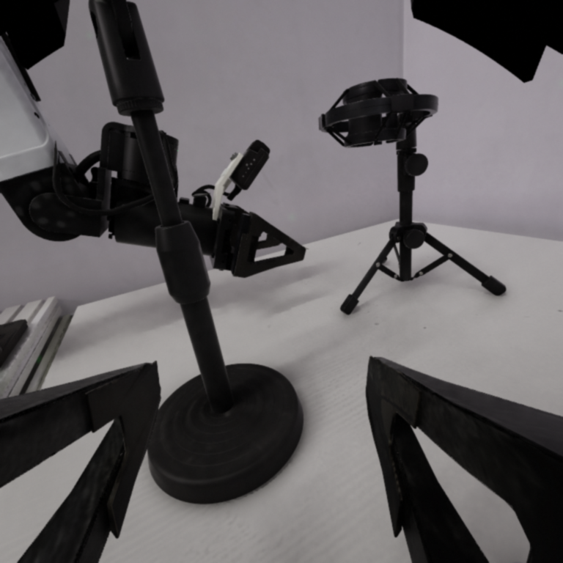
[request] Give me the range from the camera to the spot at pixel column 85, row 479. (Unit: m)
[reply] approx. 0.07 m
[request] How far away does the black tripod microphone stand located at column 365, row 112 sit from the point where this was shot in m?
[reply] approx. 0.22 m
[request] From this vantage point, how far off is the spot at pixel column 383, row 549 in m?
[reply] approx. 0.14 m
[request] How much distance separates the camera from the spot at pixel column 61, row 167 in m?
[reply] approx. 0.27 m
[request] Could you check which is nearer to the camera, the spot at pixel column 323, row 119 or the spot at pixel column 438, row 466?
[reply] the spot at pixel column 438, row 466
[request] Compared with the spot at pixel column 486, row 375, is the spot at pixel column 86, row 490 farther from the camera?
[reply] no
